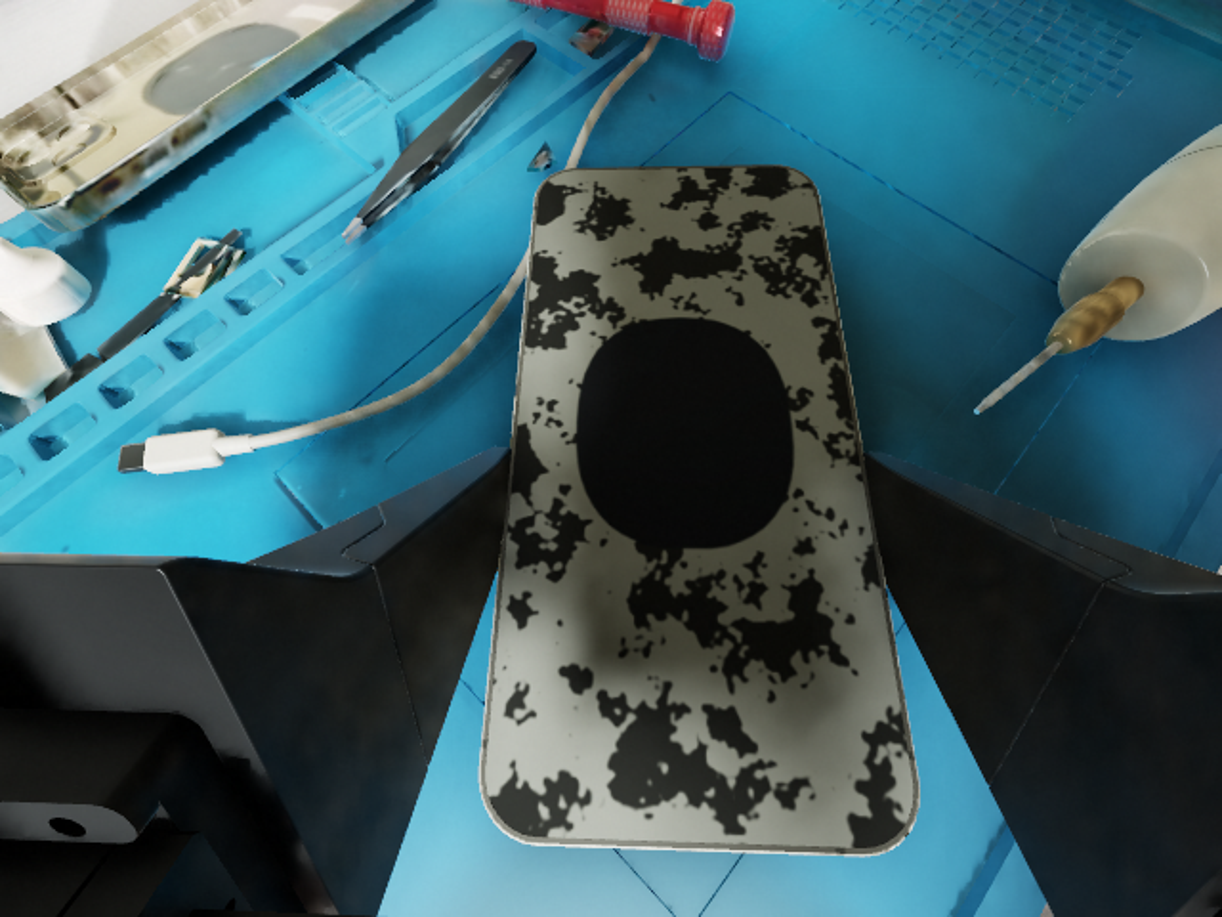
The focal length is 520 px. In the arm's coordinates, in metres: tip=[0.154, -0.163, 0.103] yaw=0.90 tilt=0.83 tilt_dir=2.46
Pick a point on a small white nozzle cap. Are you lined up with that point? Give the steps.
Small white nozzle cap: pixel (29, 293)
Where the gripper would land if lowered straight down: (666, 496)
Offset right in the image ≈ -0.166 m
Offset up in the image ≈ 0.048 m
Image right, in the arm's axes = (cos(yaw), sin(yaw)) = (cos(0.90), sin(0.90)) = (0.622, 0.783)
Image up, in the arm's axes = (-sin(yaw), cos(yaw)) = (-0.783, 0.622)
Move = offset right · image right + offset up · image up = -0.166 · (0.622, 0.783) + 0.048 · (-0.783, 0.622) = (-0.141, -0.100) m
Goal = tip + move = (0.154, -0.163) + (-0.141, -0.100) = (0.013, -0.263) m
Length of the move = √((-0.141)² + (-0.100)²) = 0.173 m
Lined up (within 0.02 m)? 0.173 ≥ 0.02, so no
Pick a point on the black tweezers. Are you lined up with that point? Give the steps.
Black tweezers: pixel (466, 113)
Where the gripper would land if lowered straight down: (666, 496)
Offset right in the image ≈ -0.062 m
Offset up in the image ≈ 0.121 m
Image right, in the arm's axes = (cos(yaw), sin(yaw)) = (cos(0.90), sin(0.90)) = (0.622, 0.783)
Image up, in the arm's axes = (-sin(yaw), cos(yaw)) = (-0.783, 0.622)
Move = offset right · image right + offset up · image up = -0.062 · (0.622, 0.783) + 0.121 · (-0.783, 0.622) = (-0.133, 0.027) m
Goal = tip + move = (0.154, -0.163) + (-0.133, 0.027) = (0.021, -0.136) m
Length of the move = √((-0.133)² + 0.027²) = 0.136 m
Lined up (within 0.02 m)? 0.136 ≥ 0.02, so no
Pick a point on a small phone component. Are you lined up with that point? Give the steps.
Small phone component: pixel (193, 285)
Where the gripper would land if lowered straight down: (666, 496)
Offset right in the image ≈ -0.132 m
Offset up in the image ≈ 0.059 m
Image right, in the arm's axes = (cos(yaw), sin(yaw)) = (cos(0.90), sin(0.90)) = (0.622, 0.783)
Image up, in the arm's axes = (-sin(yaw), cos(yaw)) = (-0.783, 0.622)
Move = offset right · image right + offset up · image up = -0.132 · (0.622, 0.783) + 0.059 · (-0.783, 0.622) = (-0.128, -0.067) m
Goal = tip + move = (0.154, -0.163) + (-0.128, -0.067) = (0.026, -0.230) m
Length of the move = √((-0.128)² + (-0.067)²) = 0.144 m
Lined up (within 0.02 m)? 0.144 ≥ 0.02, so no
